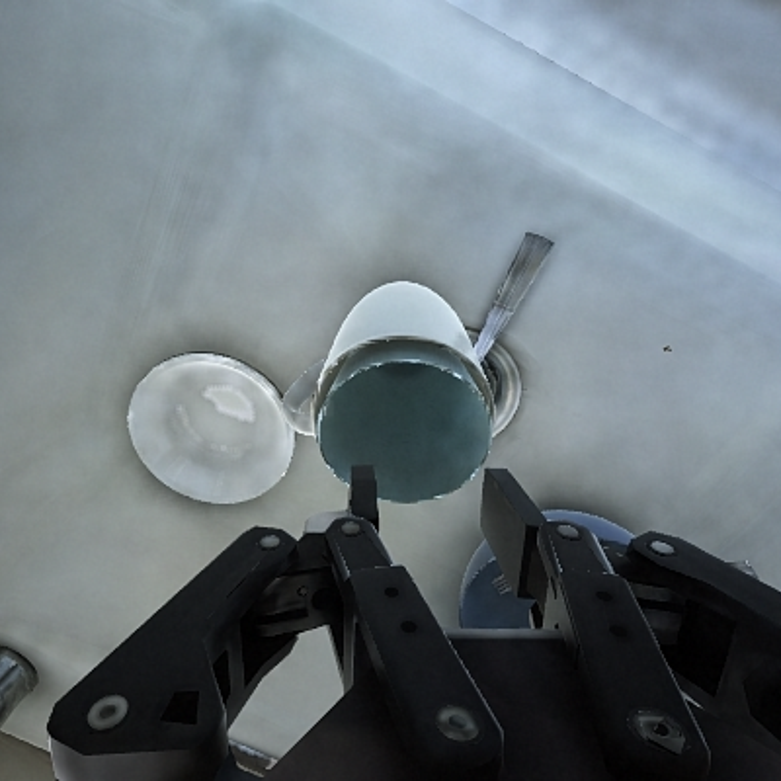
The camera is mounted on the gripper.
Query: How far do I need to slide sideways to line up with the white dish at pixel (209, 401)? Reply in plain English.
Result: It comes to 13.9 cm left.
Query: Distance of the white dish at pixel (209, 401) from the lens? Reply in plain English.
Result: That's 44.5 cm.
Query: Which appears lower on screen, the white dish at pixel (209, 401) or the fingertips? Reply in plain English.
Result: The fingertips are lower in the picture.
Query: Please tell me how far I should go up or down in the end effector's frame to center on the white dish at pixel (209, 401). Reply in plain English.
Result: Shift 4.6 cm down.
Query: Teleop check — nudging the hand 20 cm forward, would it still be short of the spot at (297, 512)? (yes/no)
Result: yes
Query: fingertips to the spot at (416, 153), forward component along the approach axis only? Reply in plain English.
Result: 22.4 cm in the pointing direction.
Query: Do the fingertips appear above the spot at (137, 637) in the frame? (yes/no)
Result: Yes.
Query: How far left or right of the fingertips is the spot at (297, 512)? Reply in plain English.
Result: 6.7 cm left, approximately.
